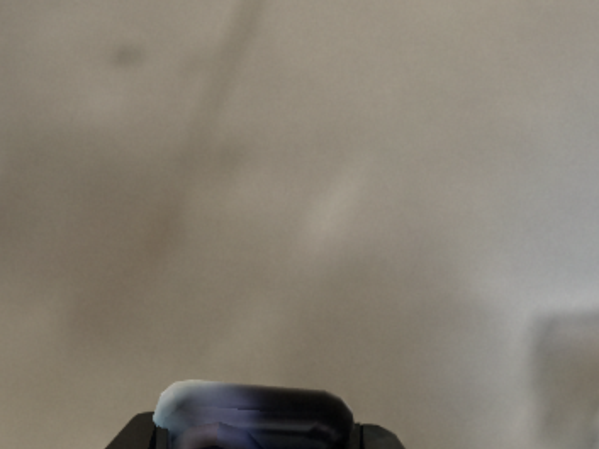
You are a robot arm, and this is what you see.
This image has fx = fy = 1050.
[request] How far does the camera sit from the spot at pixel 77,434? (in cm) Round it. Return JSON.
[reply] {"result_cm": 18}
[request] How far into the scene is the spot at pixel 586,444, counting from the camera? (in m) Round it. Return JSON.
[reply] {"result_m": 0.18}
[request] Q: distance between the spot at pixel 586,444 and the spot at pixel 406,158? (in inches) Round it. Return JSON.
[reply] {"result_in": 2}
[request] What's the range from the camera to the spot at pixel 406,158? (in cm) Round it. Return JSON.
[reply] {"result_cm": 17}
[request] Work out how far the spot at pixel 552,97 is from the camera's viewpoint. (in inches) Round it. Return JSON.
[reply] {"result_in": 7}
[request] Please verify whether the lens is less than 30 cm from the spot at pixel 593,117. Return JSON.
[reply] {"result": true}
